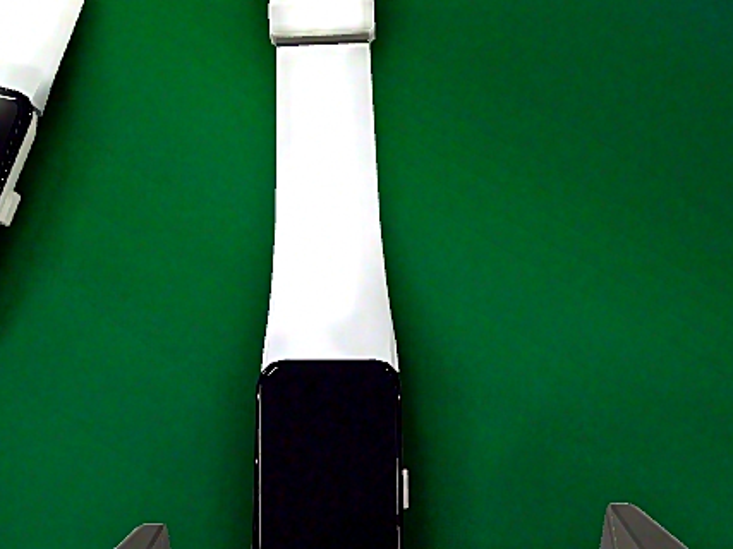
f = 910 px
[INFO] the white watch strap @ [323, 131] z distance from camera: 0.17 m
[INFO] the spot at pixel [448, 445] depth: 0.16 m
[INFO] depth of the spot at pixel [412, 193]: 0.17 m
